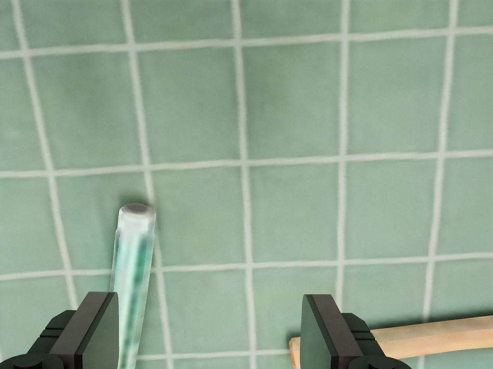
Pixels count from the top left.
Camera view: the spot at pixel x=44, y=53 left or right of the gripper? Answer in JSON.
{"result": "left"}

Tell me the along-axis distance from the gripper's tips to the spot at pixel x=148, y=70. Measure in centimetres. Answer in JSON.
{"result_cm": 8.5}

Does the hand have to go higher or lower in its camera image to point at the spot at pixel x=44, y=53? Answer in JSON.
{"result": "up"}

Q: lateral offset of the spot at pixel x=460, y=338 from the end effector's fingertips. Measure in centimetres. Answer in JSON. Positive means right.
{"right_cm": 10.5}

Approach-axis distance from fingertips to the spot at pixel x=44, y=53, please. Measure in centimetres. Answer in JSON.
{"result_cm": 8.5}

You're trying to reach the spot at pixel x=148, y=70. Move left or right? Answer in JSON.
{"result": "left"}

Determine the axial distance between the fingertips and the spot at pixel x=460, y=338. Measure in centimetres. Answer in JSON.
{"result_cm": 9.2}

